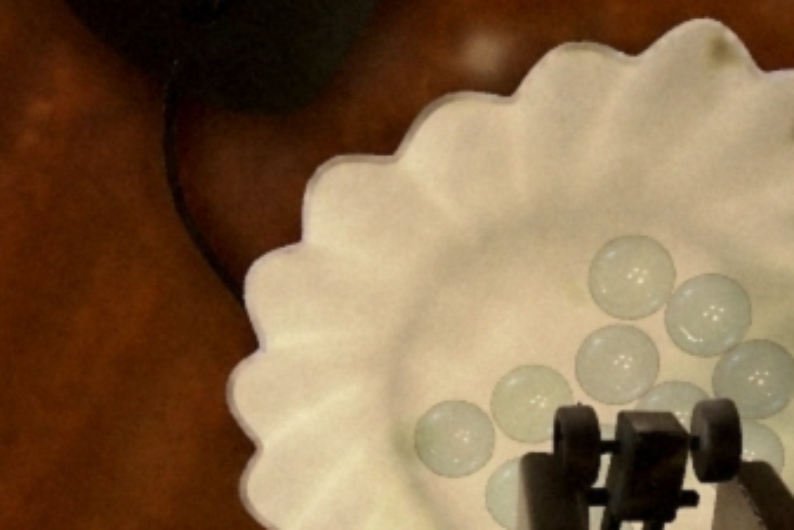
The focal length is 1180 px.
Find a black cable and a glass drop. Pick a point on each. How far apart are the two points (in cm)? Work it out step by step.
Black cable: pixel (180, 201), depth ≈ 24.2 cm
Glass drop: pixel (616, 373), depth ≈ 24.5 cm
Offset across the image ≈ 9.6 cm
Depth offset = 24.5 − 24.2 = 0.3 cm
Distance = √(offset across the image² + depth offset²) = √(9.6² + 0.3²) = 9.6 cm
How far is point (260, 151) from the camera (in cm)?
24.4
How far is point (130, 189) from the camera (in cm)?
24.7
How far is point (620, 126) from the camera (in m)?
0.22
